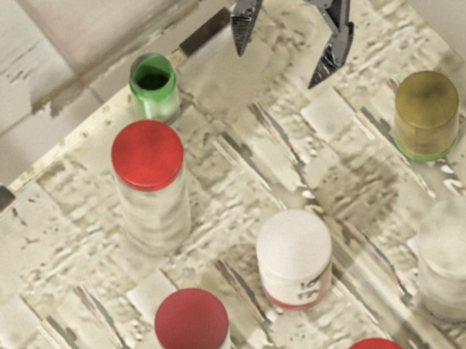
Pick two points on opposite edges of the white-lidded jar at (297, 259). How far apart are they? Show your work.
Real span ≈ 9.2 cm
Edges: (258, 259), (331, 259)
Apparent span = 331 - 258 = 73 px
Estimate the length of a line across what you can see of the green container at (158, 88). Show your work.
Real span ≈ 5.9 cm
Edges: (131, 92), (177, 87)
Apparent span = √((177 - 131)² + (92 - 87)²) = 46 px
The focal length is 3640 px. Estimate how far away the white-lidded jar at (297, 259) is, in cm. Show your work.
Distance from the camera = focal length × real span / apparent span = 3640 × 9.2 / 73 = 458.7 cm
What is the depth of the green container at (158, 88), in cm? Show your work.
Distance from the camera = focal length × real span / apparent span = 3640 × 5.9 / 46 = 466.9 cm
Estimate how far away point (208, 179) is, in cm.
467.7
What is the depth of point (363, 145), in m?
4.696
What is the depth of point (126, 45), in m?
5.538
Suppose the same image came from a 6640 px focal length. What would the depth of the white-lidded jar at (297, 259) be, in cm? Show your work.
Distance from the camera = focal length × real span / apparent span = 6640 × 9.2 / 73 = 836.8 cm
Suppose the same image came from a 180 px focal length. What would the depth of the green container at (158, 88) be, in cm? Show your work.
Distance from the camera = focal length × real span / apparent span = 180 × 5.9 / 46 = 23.1 cm
